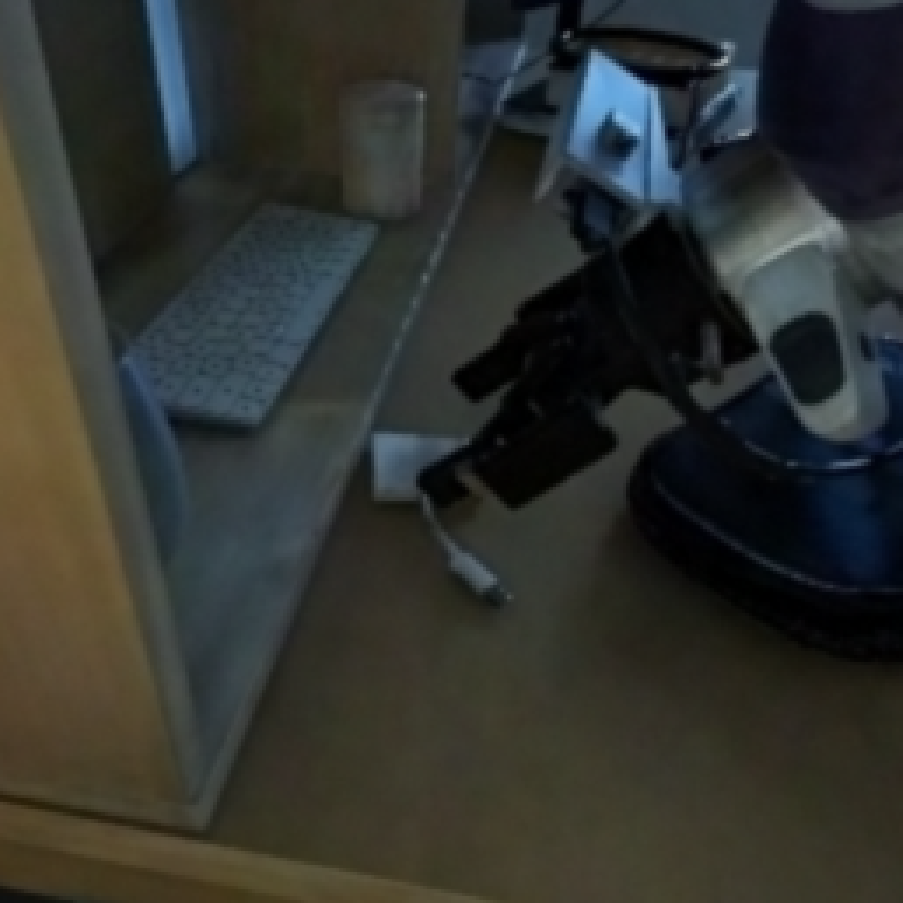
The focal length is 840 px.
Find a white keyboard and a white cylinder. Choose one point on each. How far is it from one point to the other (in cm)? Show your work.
White keyboard: at (281, 260), depth ≈ 60.9 cm
White cylinder: at (386, 148), depth ≈ 65.5 cm
Difference across the image ≈ 12.0 cm
Depth difference = 65.5 − 60.9 = 4.6 cm
Total distance = √(difference across the image² + depth difference²) = √(12.0² + 4.6²) = 12.9 cm
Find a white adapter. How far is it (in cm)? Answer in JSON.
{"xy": [393, 477], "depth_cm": 44.8}
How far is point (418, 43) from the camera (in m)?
0.692
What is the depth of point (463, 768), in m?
0.327
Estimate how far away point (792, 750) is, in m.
0.341
